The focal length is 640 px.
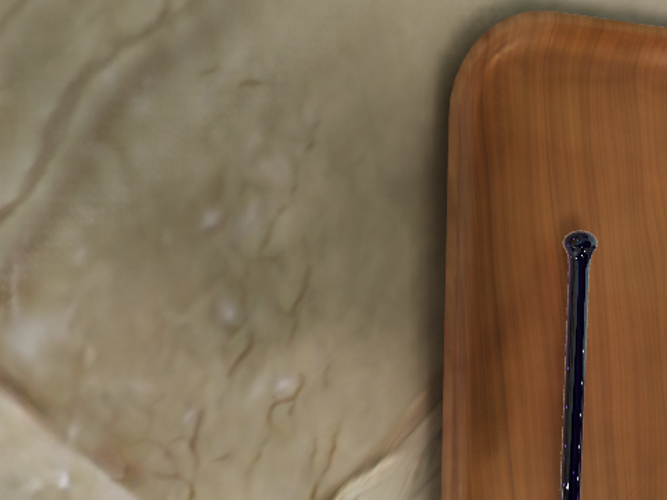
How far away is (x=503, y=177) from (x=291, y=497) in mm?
109

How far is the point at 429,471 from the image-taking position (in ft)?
0.61

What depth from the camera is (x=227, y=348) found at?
0.18 meters

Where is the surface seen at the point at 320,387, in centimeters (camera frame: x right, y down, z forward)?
(-0.2, 3.9, 18.3)

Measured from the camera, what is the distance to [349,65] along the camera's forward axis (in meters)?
0.18

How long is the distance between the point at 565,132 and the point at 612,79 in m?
0.02

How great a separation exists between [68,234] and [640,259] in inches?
6.31

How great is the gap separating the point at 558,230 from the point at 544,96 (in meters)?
0.04

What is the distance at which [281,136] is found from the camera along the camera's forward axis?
0.18 meters

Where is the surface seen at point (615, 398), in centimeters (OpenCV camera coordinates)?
(9.0, 4.7, 18.9)

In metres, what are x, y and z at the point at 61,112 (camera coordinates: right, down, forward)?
(-0.063, -0.032, 0.175)

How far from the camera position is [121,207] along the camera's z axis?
177 millimetres

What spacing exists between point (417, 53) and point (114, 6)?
7.6cm

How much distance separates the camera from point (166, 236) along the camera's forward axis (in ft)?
0.58

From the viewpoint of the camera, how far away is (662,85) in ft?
0.62

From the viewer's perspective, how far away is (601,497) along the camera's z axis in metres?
0.19

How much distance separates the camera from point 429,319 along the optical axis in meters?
0.19
